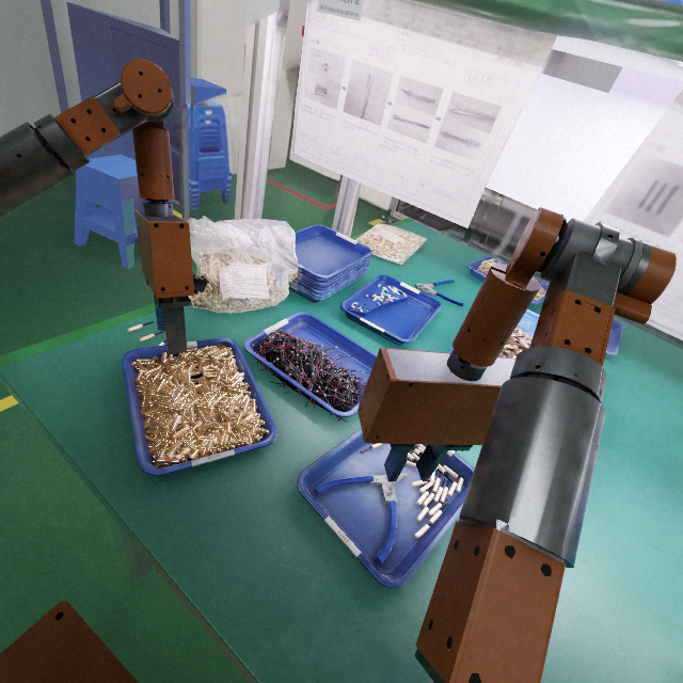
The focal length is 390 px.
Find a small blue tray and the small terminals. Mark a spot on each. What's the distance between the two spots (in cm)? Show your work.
Small blue tray: pixel (398, 318), depth ≈ 84.8 cm
Small terminals: pixel (383, 291), depth ≈ 90.2 cm
Gap across the image ≈ 7.0 cm
Depth gap = 90.2 − 84.8 = 5.4 cm
Straight-line distance = √(gap across the image² + depth gap²) = √(7.0² + 5.4²) = 8.8 cm
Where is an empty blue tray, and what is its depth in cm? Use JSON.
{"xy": [312, 243], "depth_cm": 91.7}
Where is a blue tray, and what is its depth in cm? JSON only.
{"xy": [345, 507], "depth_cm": 48.0}
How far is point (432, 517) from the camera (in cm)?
49.2
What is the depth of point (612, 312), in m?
0.243
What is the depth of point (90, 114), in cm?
39.9
